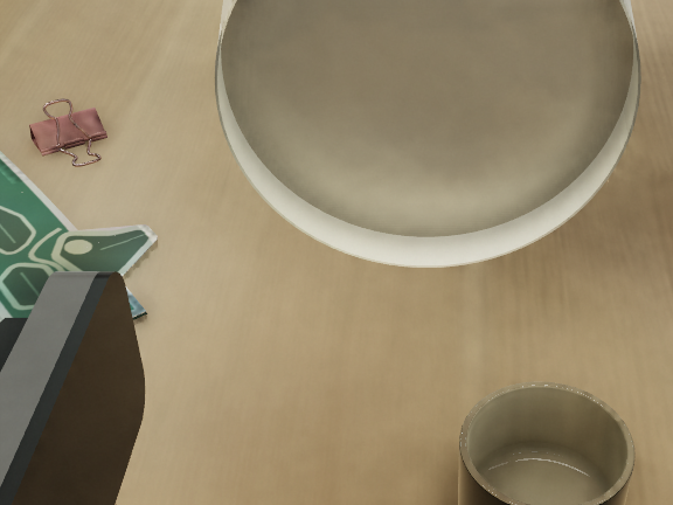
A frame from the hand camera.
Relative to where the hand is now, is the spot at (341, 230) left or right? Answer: It's left for the spot at (341, 230).
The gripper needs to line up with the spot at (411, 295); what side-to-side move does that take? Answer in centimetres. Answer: Just about 1.6 centimetres to the left.
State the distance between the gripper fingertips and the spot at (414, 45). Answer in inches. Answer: approx 1.4 inches
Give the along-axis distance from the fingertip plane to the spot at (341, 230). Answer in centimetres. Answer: Approximately 2.6 centimetres.
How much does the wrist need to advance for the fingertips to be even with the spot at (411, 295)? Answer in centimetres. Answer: 26.5 centimetres ahead.
